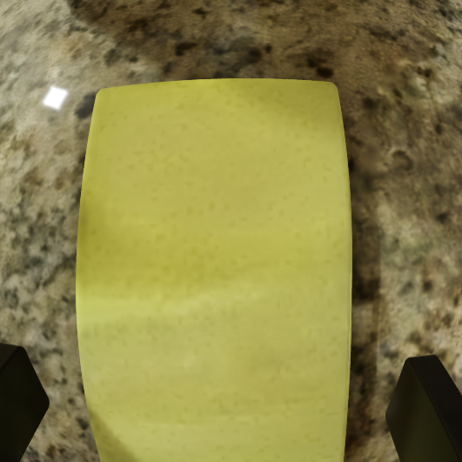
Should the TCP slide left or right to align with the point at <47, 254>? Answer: Left.
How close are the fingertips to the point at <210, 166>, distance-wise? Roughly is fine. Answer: 5 cm.
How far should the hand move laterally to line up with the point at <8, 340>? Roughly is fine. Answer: Left by 7 cm.
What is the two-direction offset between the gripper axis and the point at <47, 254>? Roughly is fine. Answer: Left by 5 cm; up by 2 cm.
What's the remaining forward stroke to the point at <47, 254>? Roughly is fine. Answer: 2 cm.
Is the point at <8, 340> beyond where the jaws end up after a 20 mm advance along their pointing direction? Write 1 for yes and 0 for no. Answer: 0
